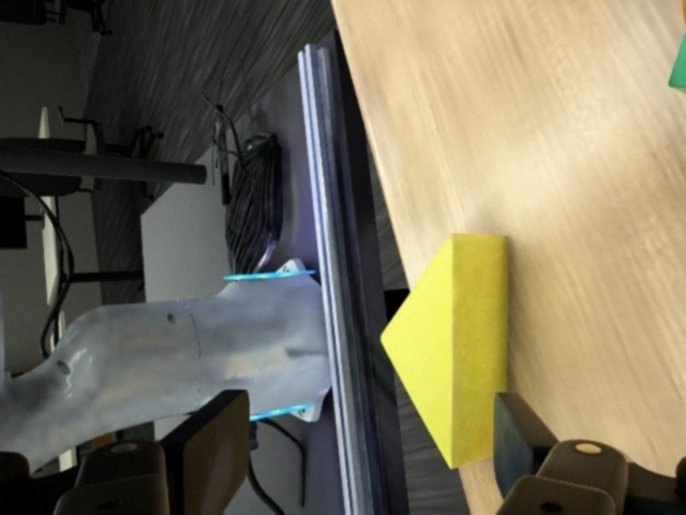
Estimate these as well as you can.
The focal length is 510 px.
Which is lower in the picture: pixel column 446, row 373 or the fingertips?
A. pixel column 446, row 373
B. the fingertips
B.
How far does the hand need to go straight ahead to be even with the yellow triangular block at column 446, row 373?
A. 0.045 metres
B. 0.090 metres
B.
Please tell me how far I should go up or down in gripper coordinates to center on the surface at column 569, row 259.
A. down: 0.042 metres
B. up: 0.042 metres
B.
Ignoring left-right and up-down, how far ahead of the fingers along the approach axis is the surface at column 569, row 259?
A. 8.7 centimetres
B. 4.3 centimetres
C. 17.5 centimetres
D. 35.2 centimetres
A.
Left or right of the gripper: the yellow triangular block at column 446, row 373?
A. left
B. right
B.
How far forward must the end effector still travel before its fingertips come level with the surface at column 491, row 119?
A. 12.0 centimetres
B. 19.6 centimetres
A.
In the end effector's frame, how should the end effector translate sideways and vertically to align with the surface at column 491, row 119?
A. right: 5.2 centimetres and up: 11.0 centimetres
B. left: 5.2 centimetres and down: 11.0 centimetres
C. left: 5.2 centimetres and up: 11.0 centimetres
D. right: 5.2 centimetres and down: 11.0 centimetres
A.
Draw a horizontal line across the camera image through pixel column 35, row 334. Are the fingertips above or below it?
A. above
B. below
B.
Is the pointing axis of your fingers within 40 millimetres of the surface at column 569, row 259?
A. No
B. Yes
A.
